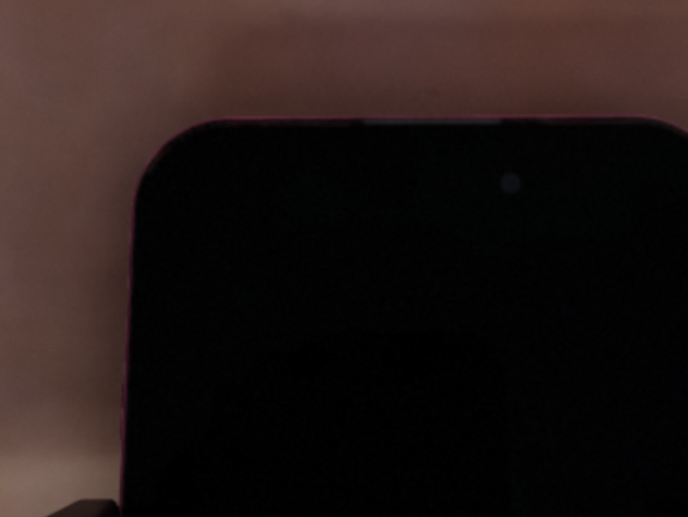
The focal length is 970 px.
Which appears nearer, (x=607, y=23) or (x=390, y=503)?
(x=390, y=503)

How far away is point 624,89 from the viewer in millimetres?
157

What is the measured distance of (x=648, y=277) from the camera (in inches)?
4.35

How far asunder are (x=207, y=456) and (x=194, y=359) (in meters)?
0.011

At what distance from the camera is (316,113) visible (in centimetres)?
15.6

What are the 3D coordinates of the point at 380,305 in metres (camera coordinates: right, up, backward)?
(0.004, -0.005, -0.111)

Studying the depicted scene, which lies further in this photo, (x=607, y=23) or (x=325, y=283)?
(x=607, y=23)

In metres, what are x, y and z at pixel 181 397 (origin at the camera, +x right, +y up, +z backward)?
(-0.018, -0.016, -0.109)

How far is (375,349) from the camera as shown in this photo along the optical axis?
4.32 inches

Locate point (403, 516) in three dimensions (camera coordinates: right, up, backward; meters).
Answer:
(0.006, -0.028, -0.106)

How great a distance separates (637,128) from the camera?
0.374 feet

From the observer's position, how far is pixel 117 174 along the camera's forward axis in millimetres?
154

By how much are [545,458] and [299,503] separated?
0.027 m

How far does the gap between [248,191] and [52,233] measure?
52 millimetres

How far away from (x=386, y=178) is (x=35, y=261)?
0.216 ft

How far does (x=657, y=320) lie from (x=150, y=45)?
9.3 centimetres

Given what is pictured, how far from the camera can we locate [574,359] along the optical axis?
4.29 inches

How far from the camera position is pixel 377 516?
0.106 m

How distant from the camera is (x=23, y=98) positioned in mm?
157

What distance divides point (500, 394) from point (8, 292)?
8.2 cm

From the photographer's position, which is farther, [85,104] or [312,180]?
[85,104]
